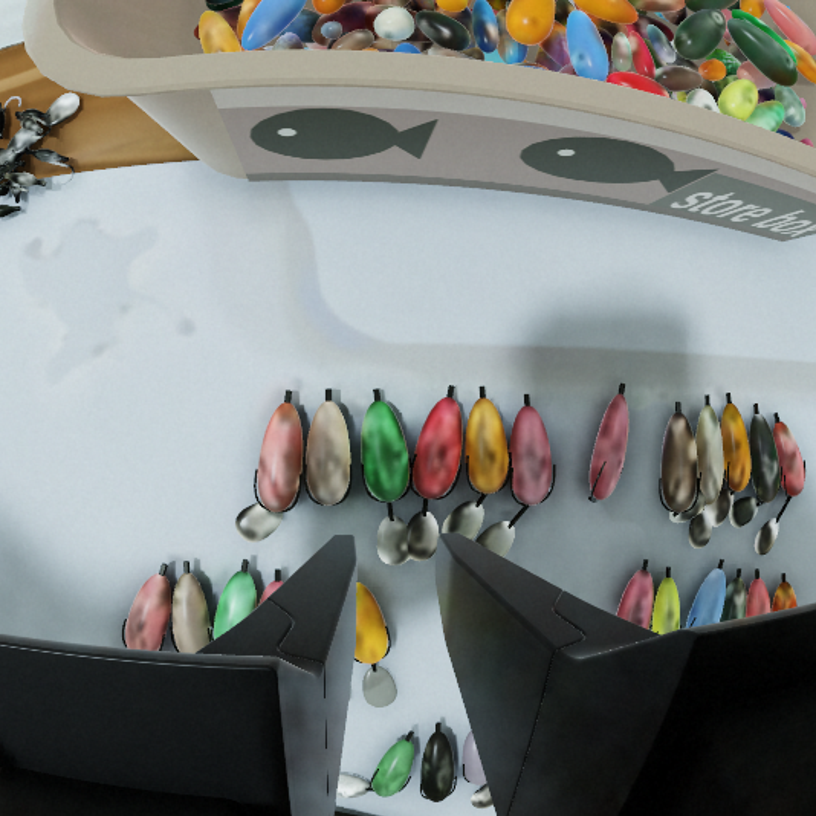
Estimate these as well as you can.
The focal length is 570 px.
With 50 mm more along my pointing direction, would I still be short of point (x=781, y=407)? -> Yes.
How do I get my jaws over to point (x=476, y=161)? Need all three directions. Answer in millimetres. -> Right by 32 mm, then up by 91 mm, then forward by 79 mm.
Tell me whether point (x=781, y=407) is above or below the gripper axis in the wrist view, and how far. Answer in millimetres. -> Up by 10 mm.
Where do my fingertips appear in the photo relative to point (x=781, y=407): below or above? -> Below.
